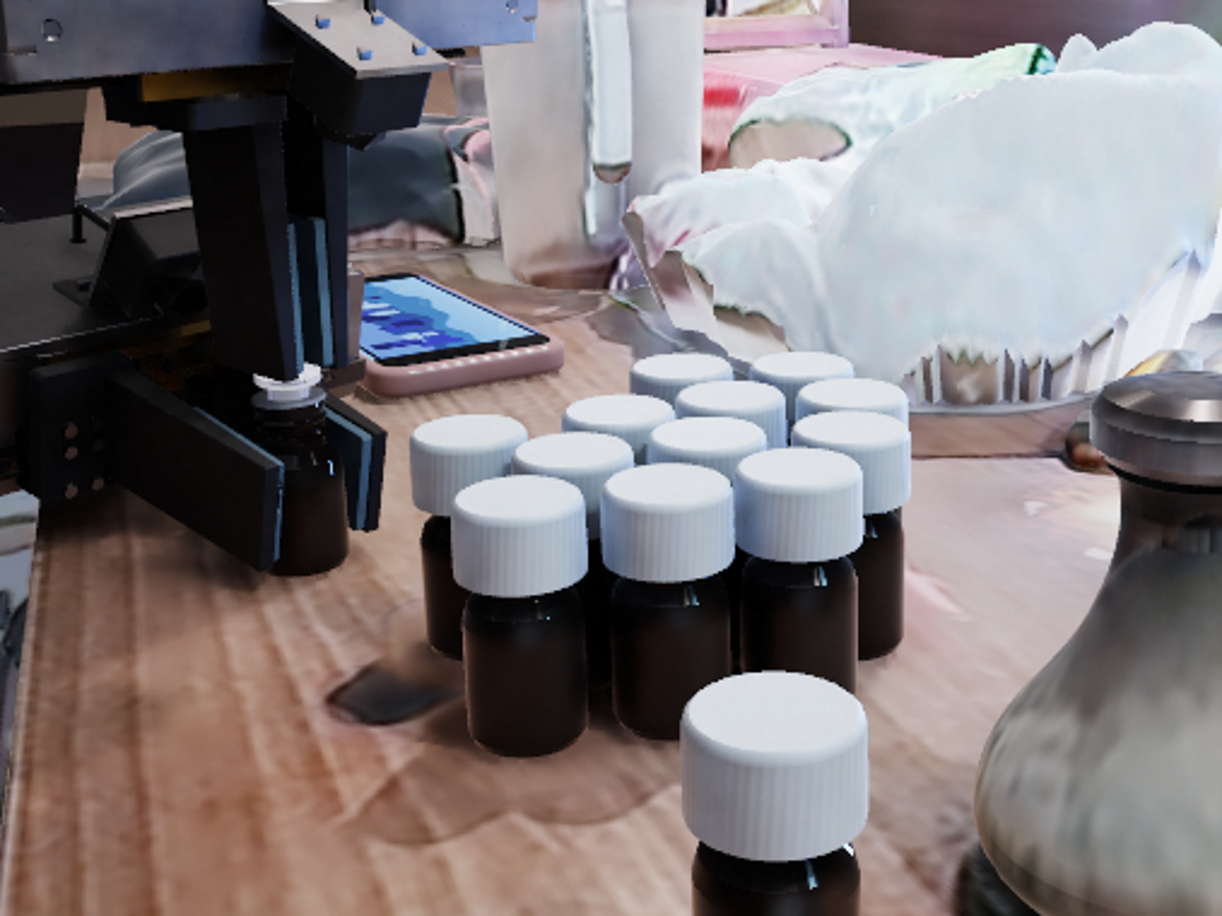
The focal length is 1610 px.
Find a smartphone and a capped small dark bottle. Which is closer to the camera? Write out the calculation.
Smartphone: at (423, 345), depth ≈ 60.7 cm
Capped small dark bottle: at (526, 656), depth ≈ 31.7 cm
Compare the depths: 31.7 < 60.7
Closer to the camera: capped small dark bottle
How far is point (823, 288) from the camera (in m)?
0.556
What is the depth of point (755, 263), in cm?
57.6
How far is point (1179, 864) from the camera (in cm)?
24.5
